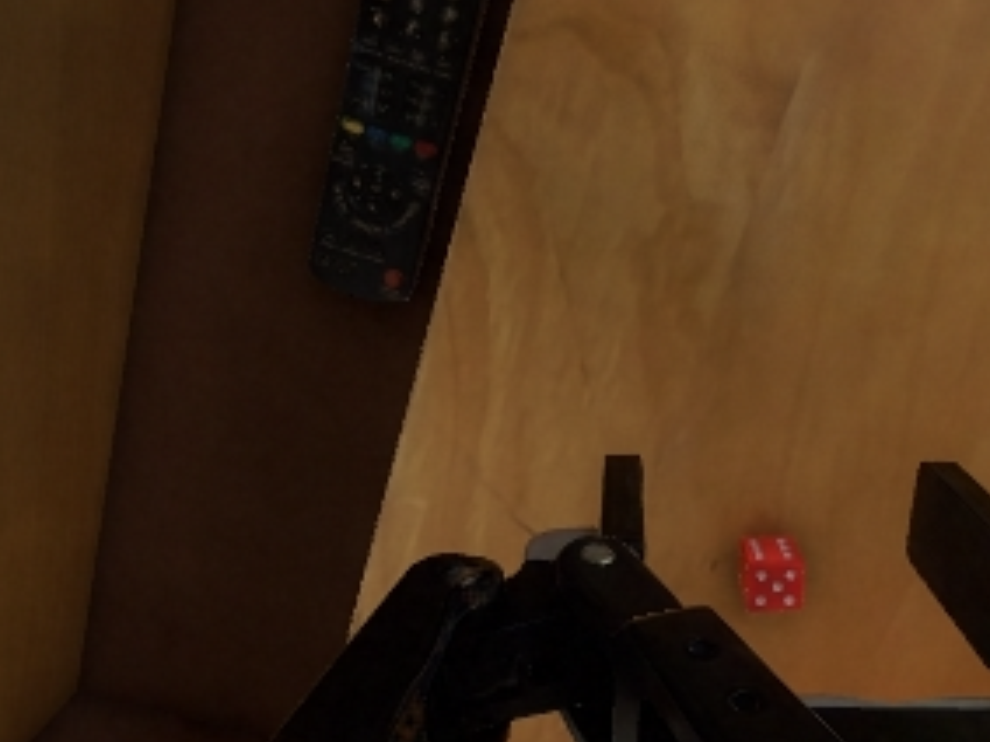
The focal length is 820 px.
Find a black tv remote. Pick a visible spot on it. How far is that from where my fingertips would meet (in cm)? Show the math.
Where the fingertips would meet: at (772, 497), depth ≈ 16.6 cm
Black tv remote: at (407, 12), depth ≈ 35.5 cm
Forward = object depth − fingertip depth = 35.5 − 16.6 = 18.9 cm
Right of the fingertips ≈ -11.9 cm
Down from the fingertips ≈ -18.7 cm
Distance = √(forward² + right² + down²) = √(18.9² + (-11.9)² + (-18.7)²) = 29.1 cm
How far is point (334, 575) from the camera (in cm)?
47.0
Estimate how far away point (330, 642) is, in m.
0.484
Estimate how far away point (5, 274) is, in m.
0.315
